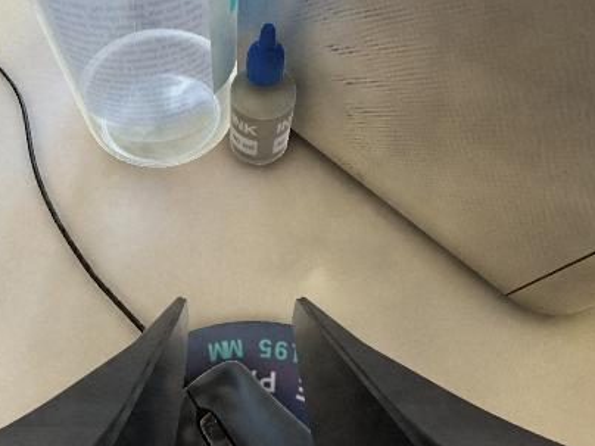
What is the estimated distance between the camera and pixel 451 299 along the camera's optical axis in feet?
0.776

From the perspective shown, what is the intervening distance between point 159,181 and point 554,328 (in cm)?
22.4

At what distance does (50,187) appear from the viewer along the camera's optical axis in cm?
22.8

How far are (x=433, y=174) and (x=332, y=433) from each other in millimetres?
152

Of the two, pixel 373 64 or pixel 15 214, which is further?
pixel 15 214

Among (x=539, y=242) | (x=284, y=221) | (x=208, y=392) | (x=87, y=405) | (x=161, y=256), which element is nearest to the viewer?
(x=87, y=405)

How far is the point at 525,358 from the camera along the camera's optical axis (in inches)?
9.01

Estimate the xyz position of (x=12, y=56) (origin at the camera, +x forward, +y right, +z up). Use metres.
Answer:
(0.269, -0.213, 0.124)

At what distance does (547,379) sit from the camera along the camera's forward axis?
0.226 m

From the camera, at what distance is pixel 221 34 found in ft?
0.603

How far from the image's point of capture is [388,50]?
0.181 m

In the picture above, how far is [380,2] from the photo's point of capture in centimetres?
16.7

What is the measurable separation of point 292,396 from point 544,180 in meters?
0.138

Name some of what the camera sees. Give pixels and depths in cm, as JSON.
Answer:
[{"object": "small bottle", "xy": [264, 117], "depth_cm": 21.5}]

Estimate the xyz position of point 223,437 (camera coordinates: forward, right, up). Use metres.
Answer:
(0.157, -0.030, -0.080)

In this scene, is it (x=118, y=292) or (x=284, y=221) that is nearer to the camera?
(x=118, y=292)

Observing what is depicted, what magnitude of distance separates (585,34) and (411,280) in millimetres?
136

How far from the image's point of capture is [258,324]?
8.31 inches
